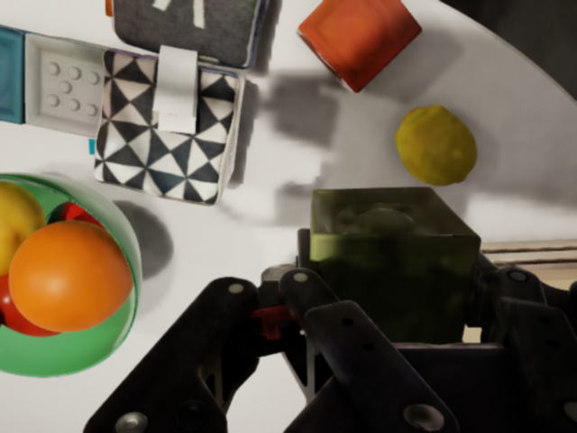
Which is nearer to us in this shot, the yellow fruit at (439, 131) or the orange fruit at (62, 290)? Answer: the orange fruit
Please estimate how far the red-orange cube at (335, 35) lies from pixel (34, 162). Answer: around 25.4 centimetres
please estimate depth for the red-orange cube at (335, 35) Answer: around 24.9 centimetres
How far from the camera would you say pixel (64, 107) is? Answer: around 26.4 centimetres
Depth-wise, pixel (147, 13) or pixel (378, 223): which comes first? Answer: pixel (378, 223)
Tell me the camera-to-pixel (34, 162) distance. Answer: around 32.8 centimetres
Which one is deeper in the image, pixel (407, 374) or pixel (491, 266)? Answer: pixel (491, 266)
